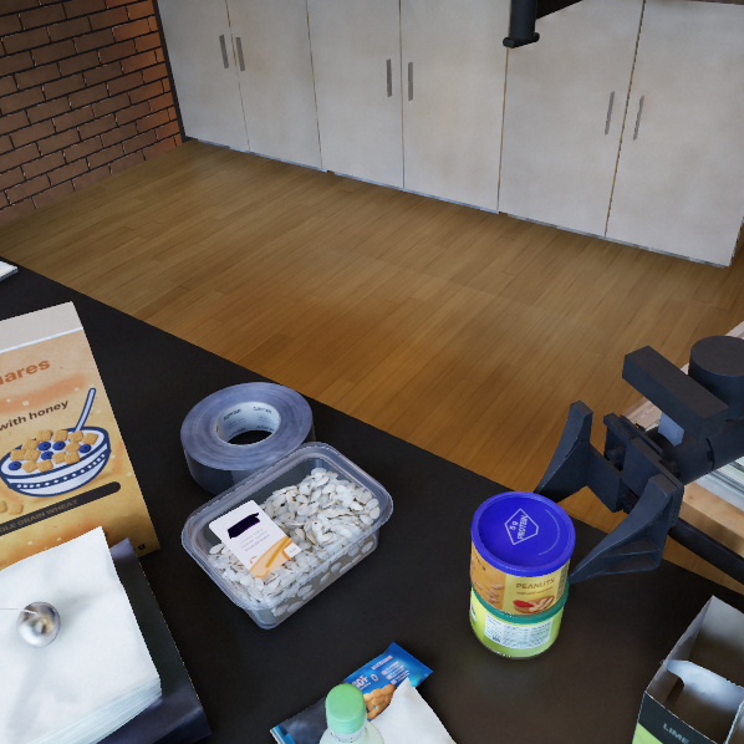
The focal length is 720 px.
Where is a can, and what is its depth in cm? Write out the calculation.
Location: (508, 595)
Edge pixels: (470, 574), (563, 591)
Apparent span = sqrt((563 - 470)^2 + (591 - 574)^2) = 95 px
True span: about 8.0 cm
Distance from the camera = focal length * true span / apparent span = 720 * 8.0 / 95 = 60.6 cm
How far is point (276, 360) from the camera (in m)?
2.248
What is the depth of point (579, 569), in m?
0.601
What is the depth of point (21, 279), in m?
1.231
